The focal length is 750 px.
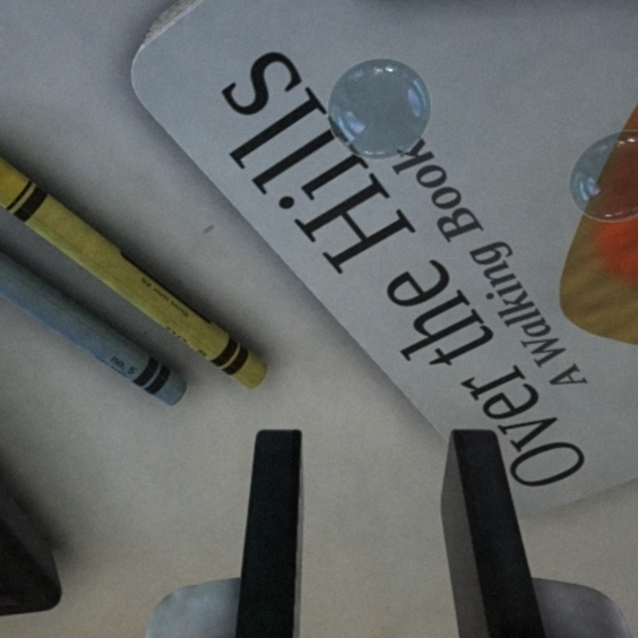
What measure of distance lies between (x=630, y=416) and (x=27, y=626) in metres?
0.23

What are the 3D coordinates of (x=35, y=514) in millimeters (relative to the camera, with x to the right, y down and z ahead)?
(-90, 62, 240)

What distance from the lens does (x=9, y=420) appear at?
0.695 ft

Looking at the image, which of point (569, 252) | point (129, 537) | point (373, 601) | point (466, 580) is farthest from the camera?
point (373, 601)

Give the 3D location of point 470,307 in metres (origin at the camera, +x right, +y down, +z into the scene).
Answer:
(0.033, -0.003, 0.164)

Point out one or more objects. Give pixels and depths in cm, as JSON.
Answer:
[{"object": "glass gem", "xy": [388, 97], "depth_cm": 12.5}, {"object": "pale blue crayon", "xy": [16, 278], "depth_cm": 17.2}]

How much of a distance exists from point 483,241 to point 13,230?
10.5 cm

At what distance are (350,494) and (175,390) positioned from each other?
70 millimetres

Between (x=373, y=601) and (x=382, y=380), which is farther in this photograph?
(x=373, y=601)

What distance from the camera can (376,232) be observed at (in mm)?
152

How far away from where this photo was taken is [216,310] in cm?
18.6

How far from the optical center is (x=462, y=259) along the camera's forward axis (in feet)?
0.51

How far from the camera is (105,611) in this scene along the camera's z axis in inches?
10.95

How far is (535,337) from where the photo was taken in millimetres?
169

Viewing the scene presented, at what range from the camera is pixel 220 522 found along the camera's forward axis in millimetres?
242

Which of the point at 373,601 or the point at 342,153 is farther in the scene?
the point at 373,601

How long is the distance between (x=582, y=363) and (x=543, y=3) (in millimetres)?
84

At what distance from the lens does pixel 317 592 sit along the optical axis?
0.27m
